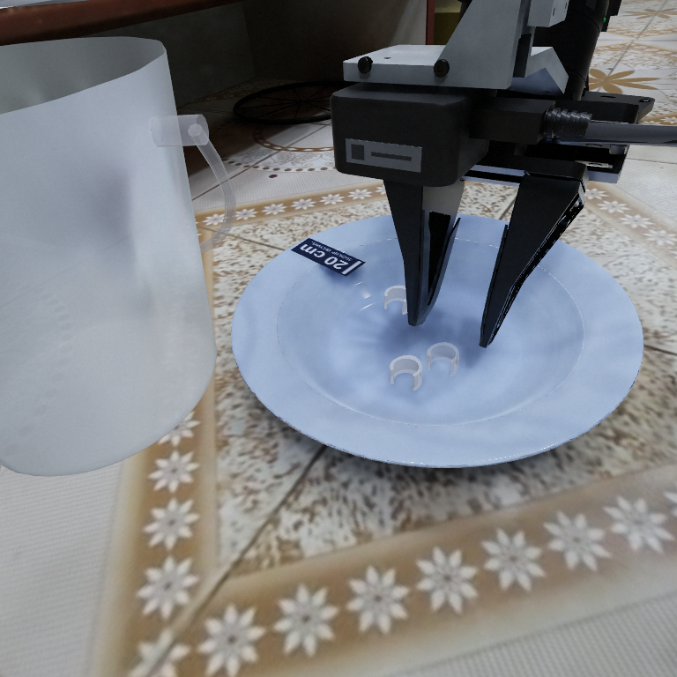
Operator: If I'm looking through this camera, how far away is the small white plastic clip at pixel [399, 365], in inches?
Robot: The image puts the small white plastic clip at pixel [399, 365] at a depth of 9.6 inches.
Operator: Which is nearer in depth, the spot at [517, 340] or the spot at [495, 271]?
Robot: The nearer to the camera, of the spot at [517, 340] and the spot at [495, 271], is the spot at [495, 271].
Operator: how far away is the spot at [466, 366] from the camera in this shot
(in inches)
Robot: The estimated depth of the spot at [466, 366] from the camera is 9.8 inches.
